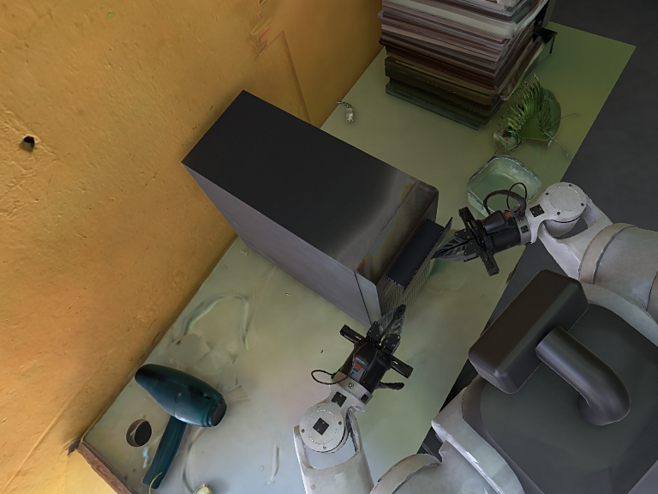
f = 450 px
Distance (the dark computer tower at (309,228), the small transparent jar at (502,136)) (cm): 65.5
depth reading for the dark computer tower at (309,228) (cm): 74.5
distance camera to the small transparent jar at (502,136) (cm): 113.2
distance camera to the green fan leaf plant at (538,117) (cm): 111.7
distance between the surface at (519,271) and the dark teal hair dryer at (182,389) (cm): 138.3
